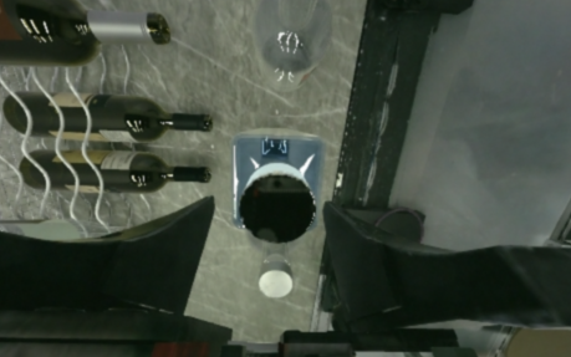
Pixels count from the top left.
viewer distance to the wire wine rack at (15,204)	26.7 cm
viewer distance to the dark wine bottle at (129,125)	28.2 cm
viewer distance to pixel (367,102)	37.3 cm
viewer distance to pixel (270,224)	8.6 cm
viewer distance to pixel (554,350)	104.2 cm
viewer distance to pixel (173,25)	32.1 cm
